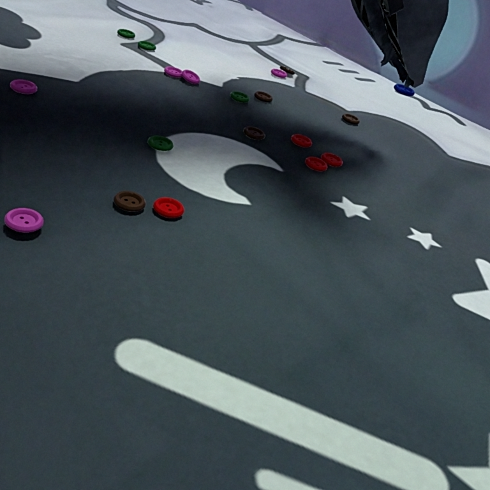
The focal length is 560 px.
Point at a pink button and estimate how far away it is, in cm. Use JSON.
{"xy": [31, 218], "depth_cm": 17.8}
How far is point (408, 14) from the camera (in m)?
0.24
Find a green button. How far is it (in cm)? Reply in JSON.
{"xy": [155, 140], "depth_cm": 24.7}
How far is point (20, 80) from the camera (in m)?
0.25
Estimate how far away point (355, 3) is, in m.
0.28
